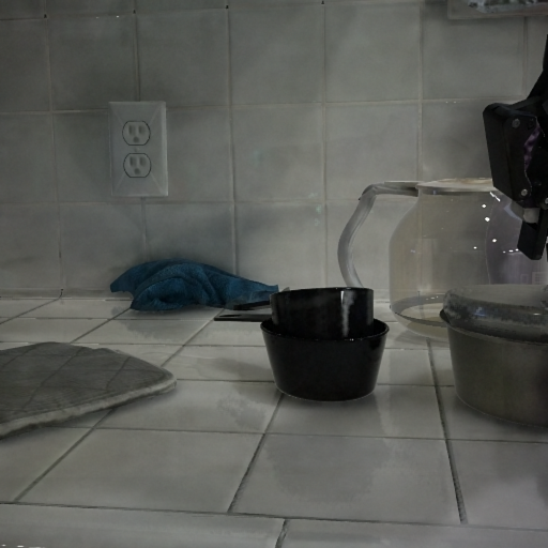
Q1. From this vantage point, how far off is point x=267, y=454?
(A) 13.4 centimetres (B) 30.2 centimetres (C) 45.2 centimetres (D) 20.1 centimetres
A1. (C)

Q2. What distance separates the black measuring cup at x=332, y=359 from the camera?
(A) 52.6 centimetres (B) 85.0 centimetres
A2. (A)

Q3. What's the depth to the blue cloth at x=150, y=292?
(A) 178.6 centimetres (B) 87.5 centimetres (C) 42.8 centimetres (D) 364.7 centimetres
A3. (B)

